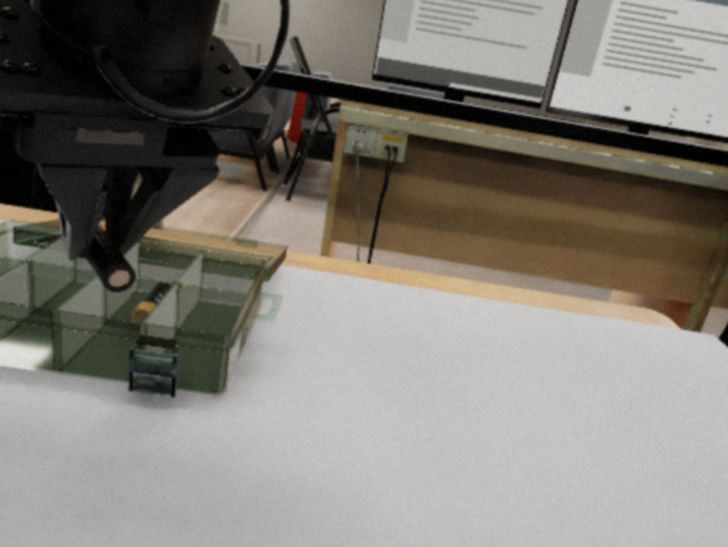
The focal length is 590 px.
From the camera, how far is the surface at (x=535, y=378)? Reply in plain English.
Close to 43.0 cm.
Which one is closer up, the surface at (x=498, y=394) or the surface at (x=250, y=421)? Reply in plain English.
Closer: the surface at (x=250, y=421)
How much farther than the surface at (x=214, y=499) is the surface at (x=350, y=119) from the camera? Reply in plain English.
About 136.4 cm.
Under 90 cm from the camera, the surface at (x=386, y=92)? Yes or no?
no
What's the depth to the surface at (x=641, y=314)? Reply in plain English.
The depth is 65.5 cm.
